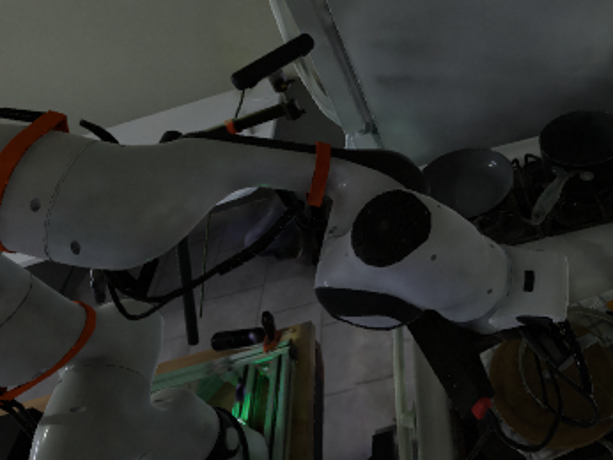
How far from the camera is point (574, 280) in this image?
77.2 centimetres

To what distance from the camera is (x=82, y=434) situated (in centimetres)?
69.3

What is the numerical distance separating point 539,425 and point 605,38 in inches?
29.91

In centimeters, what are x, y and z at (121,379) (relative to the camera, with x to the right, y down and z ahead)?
(-21.6, 18.3, 74.5)

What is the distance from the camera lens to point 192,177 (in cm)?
47.1

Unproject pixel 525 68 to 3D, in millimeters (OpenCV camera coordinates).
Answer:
(471, -348, 943)

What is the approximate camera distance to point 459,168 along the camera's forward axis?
101.1 cm

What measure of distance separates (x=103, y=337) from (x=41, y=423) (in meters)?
0.110

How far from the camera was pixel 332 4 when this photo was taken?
36.13 inches

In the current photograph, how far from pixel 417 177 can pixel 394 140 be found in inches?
25.70

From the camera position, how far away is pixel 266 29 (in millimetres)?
2130

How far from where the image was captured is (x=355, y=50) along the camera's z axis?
977 millimetres

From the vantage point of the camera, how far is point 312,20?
3.107 ft

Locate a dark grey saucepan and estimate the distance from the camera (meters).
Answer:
(583, 147), 0.898 meters
